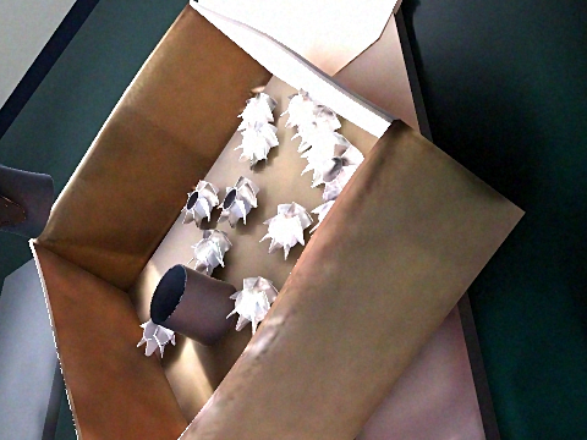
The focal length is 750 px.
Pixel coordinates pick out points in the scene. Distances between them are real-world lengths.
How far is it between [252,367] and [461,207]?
0.470 feet

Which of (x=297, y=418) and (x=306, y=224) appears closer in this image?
(x=297, y=418)

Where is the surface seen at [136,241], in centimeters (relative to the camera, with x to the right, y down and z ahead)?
(-16.3, 2.2, 78.7)

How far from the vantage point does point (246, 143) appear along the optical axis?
2.266 ft

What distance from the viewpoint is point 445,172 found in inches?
15.67

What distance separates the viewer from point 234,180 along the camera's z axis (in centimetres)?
72.5

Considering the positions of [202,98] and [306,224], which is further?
[202,98]

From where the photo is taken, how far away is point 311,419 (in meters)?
0.433

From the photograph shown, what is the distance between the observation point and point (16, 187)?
0.619 metres

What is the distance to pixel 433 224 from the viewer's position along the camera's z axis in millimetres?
410

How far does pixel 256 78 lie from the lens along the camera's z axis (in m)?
0.755

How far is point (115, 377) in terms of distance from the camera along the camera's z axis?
23.83 inches

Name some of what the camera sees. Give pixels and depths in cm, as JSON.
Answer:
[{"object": "white impeller", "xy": [252, 142], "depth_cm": 68.7}]

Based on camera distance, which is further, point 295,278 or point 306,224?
point 306,224

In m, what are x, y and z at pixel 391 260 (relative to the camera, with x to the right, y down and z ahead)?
(0.054, 0.022, 0.409)

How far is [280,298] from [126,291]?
453mm

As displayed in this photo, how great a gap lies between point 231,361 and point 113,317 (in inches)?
6.71

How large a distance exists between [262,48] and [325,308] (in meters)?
0.283
